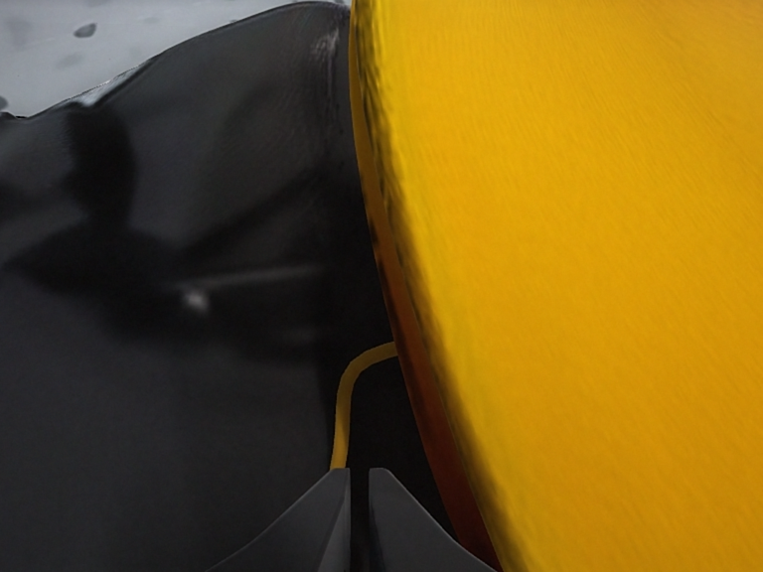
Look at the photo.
Input: Does the end effector need a leftward or rightward shift to align with the point at (70, 28)?
Output: left
Input: Along the approach direction, how far is the point at (70, 28) past the fingertips?
Output: 6.7 inches
